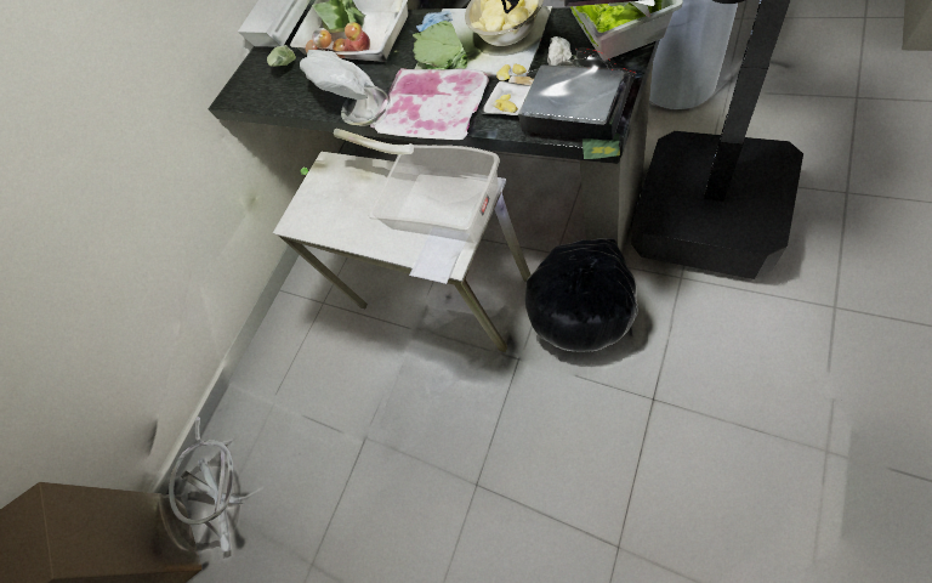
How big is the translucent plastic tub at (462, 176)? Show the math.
Physical size ≈ 41.1 cm
Edge pixels: (386, 180), (493, 199)
Apparent size = √((493 - 386)² + (199 - 180)²) = 109 px
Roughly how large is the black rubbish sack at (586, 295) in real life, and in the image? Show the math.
Physical size ≈ 46.3 cm
Edge pixels: (526, 309), (635, 284)
Apparent size = √((635 - 526)² + (309 - 284)²) = 112 px
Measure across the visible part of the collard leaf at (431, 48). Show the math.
Physical size ≈ 18.4 cm
Edge pixels: (415, 56), (457, 37)
Apparent size = √((457 - 415)² + (56 - 37)²) = 46 px
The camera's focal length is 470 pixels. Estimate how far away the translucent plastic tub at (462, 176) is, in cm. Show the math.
Depth = focal length × physical size / apparent size = 470 × 41.1 / 109 = 177.2 cm
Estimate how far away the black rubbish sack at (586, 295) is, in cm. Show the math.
Depth = focal length × physical size / apparent size = 470 × 46.3 / 112 = 194.3 cm
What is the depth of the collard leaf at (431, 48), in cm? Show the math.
Depth = focal length × physical size / apparent size = 470 × 18.4 / 46 = 188.0 cm
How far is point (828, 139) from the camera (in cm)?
231.9
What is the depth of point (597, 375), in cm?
210.8
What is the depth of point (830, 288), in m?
2.010
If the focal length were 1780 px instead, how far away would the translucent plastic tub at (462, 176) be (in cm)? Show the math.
Depth = focal length × physical size / apparent size = 1780 × 41.1 / 109 = 671.2 cm
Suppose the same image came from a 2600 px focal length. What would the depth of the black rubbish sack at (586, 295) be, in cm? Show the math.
Depth = focal length × physical size / apparent size = 2600 × 46.3 / 112 = 1074.8 cm
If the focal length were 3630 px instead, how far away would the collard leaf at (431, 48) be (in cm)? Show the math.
Depth = focal length × physical size / apparent size = 3630 × 18.4 / 46 = 1452.0 cm
